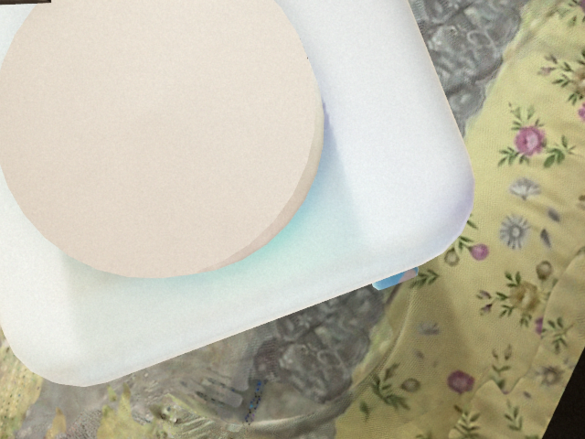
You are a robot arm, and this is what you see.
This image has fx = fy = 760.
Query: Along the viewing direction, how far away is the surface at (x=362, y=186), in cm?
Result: Looks like 25 cm.
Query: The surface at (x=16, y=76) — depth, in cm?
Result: Estimated at 23 cm.
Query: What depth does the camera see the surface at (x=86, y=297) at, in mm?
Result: It's about 255 mm away.
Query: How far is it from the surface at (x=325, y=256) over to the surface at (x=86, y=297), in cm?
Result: approx 8 cm
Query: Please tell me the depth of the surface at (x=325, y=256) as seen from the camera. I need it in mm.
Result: About 246 mm from the camera.
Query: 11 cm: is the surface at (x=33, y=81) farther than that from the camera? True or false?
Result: True.
